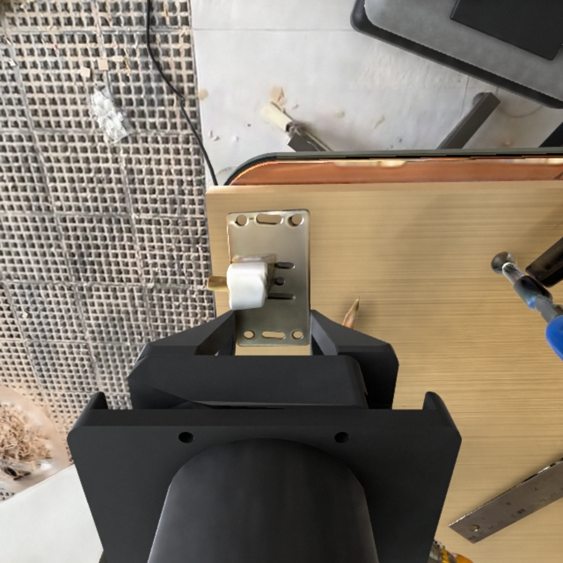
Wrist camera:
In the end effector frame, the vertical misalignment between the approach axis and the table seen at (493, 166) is 7cm up.
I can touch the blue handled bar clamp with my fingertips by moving 14cm right, 3cm up and 1cm forward.
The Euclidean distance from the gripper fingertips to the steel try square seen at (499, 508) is 28cm.
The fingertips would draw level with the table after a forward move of 6cm.
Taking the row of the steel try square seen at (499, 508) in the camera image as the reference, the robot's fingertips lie above it.
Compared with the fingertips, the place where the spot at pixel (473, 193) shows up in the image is higher.
